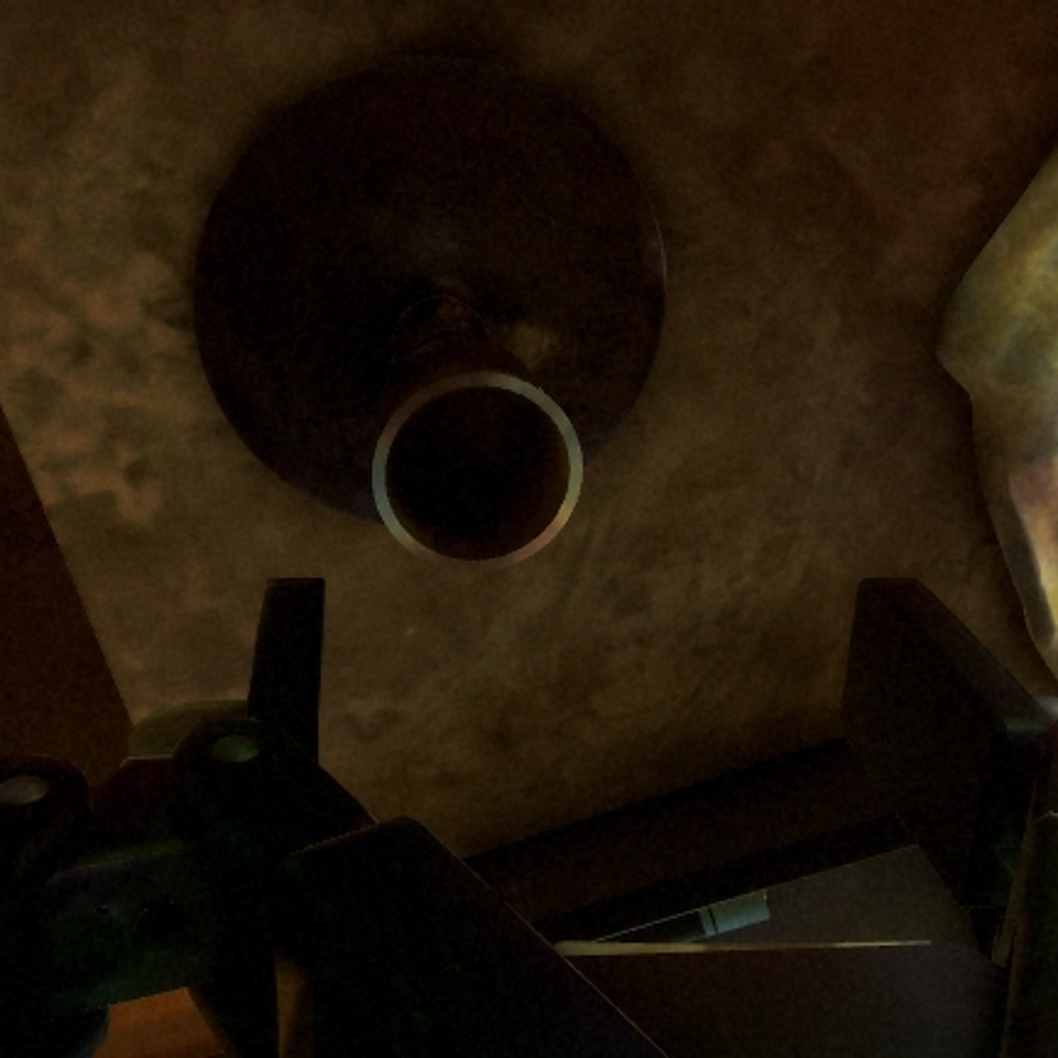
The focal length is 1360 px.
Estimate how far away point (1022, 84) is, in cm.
25.9
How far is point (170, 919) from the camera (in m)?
0.125
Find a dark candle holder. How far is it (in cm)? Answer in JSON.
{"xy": [420, 206], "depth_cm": 25.1}
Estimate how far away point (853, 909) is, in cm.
32.8
